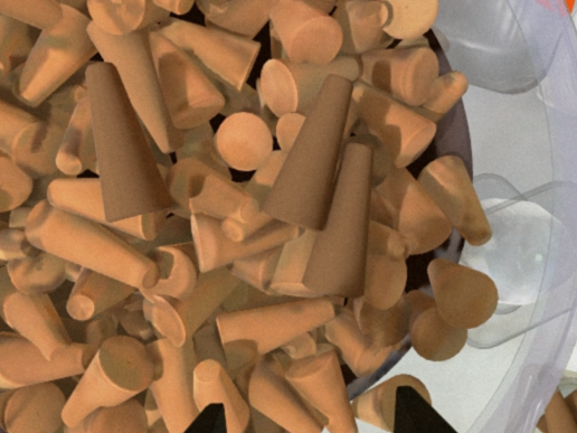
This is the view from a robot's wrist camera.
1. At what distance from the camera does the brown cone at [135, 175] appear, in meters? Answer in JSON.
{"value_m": 0.137}
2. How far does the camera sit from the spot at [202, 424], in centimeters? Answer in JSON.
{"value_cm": 9.7}
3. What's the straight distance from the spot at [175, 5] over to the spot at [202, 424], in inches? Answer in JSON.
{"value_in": 4.3}
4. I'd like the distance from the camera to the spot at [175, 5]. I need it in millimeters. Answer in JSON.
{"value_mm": 150}
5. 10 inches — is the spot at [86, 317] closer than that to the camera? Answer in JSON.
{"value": true}
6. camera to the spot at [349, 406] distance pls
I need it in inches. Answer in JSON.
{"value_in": 6.6}
